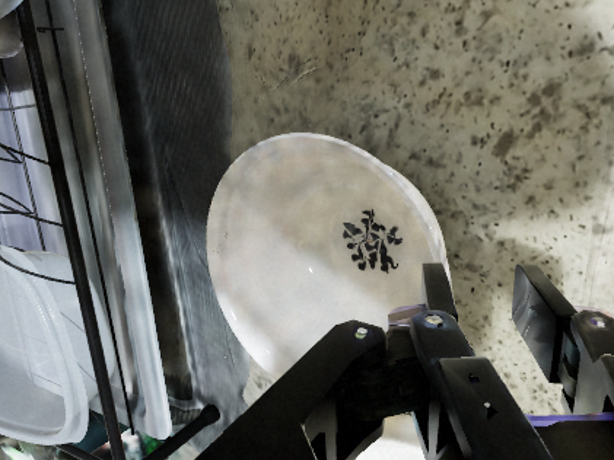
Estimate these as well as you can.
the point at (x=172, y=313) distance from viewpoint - 17 in
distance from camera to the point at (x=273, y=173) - 11 in
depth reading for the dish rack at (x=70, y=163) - 16 in
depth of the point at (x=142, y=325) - 15 in
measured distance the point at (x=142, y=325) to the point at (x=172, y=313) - 3 in
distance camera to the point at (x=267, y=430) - 4 in
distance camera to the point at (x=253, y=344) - 12 in
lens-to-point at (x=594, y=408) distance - 4 in
